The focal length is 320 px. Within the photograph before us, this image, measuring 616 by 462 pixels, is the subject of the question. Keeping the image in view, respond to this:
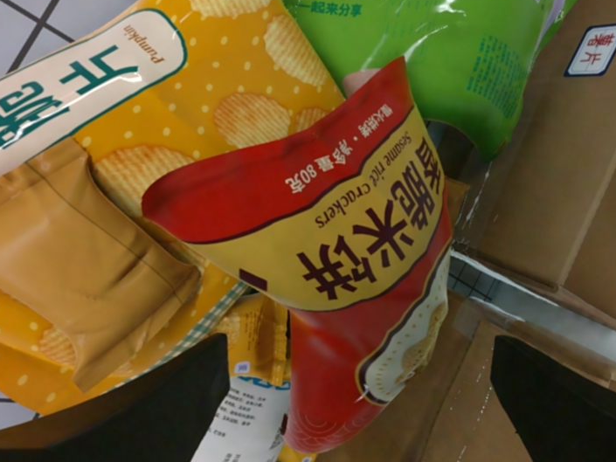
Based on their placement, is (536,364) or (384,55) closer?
(536,364)

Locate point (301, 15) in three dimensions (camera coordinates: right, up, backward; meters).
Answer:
(-0.002, 0.129, -0.189)

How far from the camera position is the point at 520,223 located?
198mm

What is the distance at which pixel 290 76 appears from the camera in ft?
0.509

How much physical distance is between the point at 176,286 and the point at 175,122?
0.068 m

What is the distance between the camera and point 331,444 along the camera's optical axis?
174 millimetres

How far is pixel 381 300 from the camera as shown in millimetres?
121

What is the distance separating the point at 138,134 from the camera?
0.129 m

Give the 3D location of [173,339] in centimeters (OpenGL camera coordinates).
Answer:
(-6.4, -5.3, -17.2)

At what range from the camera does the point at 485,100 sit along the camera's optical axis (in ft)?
0.564

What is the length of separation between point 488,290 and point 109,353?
16.62 inches

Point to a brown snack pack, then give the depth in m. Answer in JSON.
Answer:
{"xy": [20, 223], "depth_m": 0.114}

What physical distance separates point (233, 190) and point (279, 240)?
2.2cm

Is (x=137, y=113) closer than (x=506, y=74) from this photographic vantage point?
Yes

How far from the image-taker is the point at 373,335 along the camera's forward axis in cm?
13.0

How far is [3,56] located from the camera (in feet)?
0.551

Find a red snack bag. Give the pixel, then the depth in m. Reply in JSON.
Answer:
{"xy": [336, 258], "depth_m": 0.115}

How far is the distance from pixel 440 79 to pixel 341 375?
0.170 metres

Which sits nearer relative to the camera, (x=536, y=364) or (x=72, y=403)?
(x=536, y=364)
